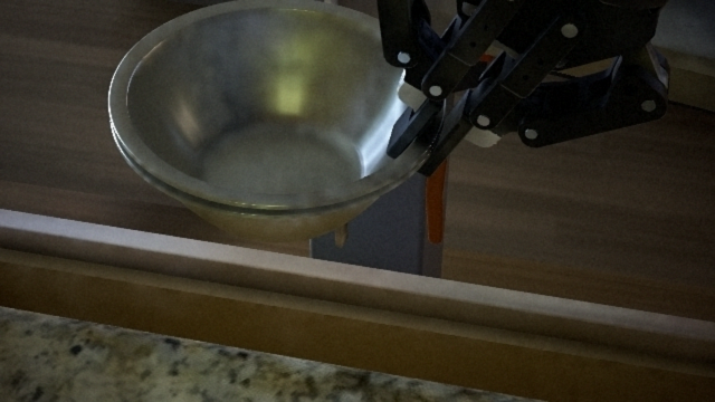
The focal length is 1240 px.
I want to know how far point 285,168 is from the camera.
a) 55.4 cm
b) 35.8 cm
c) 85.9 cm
a
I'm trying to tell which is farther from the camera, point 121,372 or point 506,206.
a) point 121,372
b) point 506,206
b
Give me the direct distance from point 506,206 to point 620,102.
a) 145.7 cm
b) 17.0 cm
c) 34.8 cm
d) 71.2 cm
a
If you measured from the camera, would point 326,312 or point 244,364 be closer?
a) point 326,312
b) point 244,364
b
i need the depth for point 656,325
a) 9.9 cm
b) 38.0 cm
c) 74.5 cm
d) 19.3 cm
c
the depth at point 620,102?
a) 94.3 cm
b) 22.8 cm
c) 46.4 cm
c
